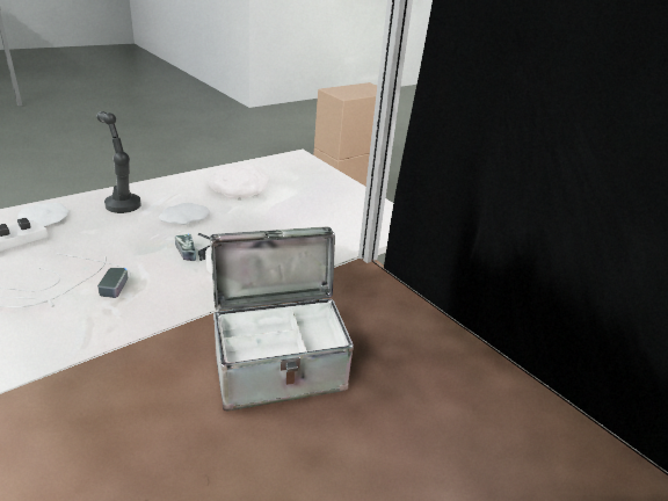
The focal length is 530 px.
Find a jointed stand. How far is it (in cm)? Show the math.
Pixel: (123, 200)
Edges: (114, 116), (123, 213)
Size in the image = √((123 - 114)² + (213 - 116)²) = 97 px
Real size ≈ 27.8 cm
Distance = focal length · real size / size in the image = 530 · 27.8 / 97 = 151.9 cm
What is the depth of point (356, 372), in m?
1.109
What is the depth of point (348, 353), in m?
1.008
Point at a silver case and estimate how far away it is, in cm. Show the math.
Pixel: (310, 253)
Edges: (268, 231), (291, 399)
Size in the image = √((291 - 268)² + (399 - 231)²) = 170 px
Real size ≈ 33.1 cm
Distance = focal length · real size / size in the image = 530 · 33.1 / 170 = 103.2 cm
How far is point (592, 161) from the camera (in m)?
0.940
